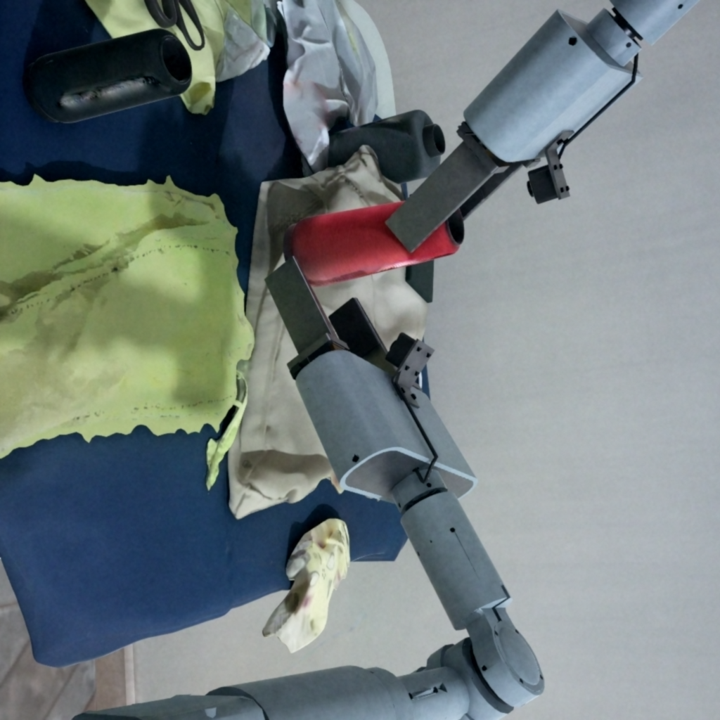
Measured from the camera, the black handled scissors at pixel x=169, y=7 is 76.6 cm away.
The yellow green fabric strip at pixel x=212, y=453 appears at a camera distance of 78.7 cm.
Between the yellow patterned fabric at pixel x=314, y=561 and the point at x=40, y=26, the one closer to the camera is the point at x=40, y=26.
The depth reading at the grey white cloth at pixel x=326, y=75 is 95.8 cm.
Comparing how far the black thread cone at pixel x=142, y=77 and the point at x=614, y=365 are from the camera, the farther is the point at x=614, y=365.
